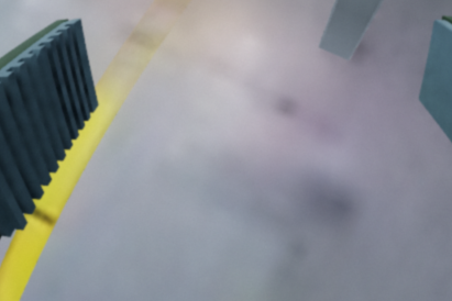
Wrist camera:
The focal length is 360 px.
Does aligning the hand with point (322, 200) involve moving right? yes
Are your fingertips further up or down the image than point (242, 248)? up
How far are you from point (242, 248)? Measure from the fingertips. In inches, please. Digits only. 12.9
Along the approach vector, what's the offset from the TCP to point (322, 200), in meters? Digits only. 0.198
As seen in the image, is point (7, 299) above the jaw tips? no
